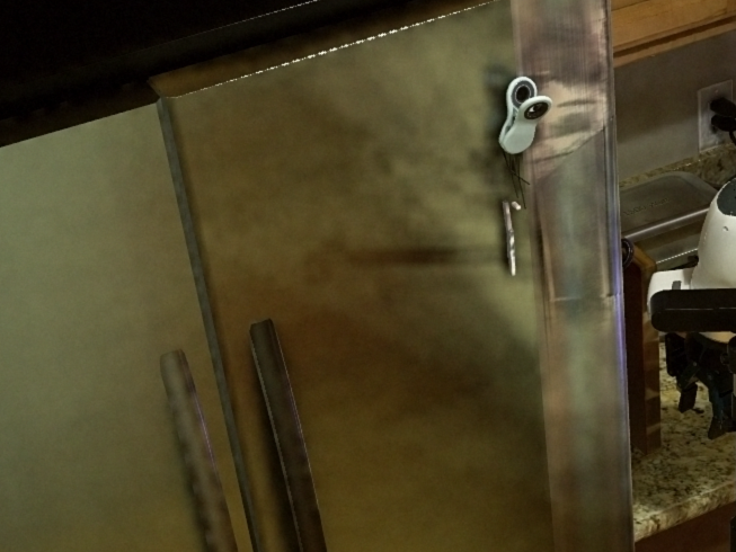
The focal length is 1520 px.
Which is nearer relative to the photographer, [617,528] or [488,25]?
[488,25]

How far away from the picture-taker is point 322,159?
4.563 feet

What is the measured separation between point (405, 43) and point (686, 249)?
41.46 inches

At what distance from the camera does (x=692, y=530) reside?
221.6 cm

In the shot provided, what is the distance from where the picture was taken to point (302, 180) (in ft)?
4.565

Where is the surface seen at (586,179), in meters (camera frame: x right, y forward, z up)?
(0.220, 1.535, 0.097)

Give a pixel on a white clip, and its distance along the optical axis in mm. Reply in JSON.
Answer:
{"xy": [521, 121], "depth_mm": 1432}

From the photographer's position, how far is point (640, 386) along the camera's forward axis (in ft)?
6.640

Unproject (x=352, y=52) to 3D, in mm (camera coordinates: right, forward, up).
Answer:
(-14, 1356, 199)

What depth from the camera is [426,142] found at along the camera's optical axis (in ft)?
4.694

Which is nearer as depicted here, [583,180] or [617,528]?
[583,180]

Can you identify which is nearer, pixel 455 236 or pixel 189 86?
pixel 189 86

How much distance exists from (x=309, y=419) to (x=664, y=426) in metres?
0.807

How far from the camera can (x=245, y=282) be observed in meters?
1.412

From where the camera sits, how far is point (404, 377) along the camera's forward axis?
5.060 ft

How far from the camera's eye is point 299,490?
1.496 meters

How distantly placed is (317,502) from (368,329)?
18.3 centimetres

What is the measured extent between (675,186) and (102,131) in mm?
1343
